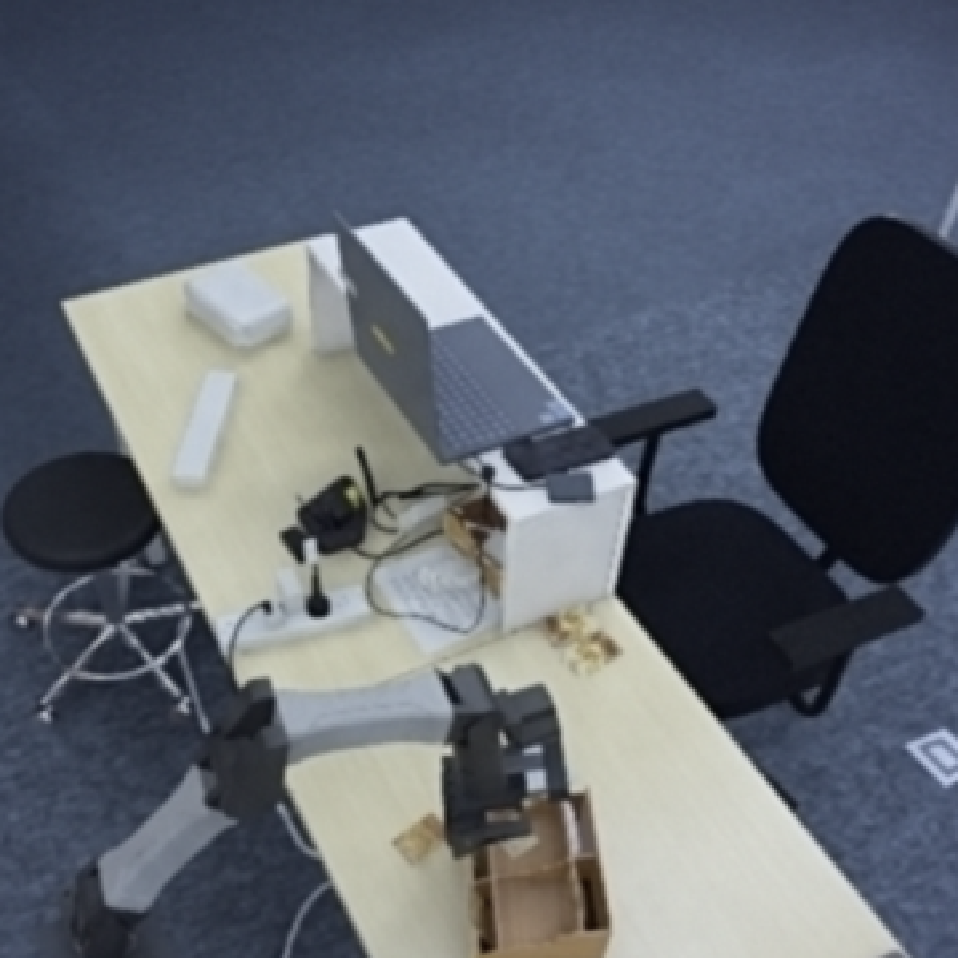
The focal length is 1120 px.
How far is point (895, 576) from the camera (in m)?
1.967
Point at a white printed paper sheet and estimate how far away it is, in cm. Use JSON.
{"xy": [421, 602], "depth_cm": 176.7}
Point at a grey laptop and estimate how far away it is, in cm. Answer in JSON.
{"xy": [467, 379], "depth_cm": 172.9}
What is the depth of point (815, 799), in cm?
240.0
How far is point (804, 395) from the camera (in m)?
2.071
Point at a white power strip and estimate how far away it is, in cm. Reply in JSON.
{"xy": [336, 613], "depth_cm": 171.6}
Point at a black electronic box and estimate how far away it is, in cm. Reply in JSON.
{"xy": [347, 536], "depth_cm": 183.4}
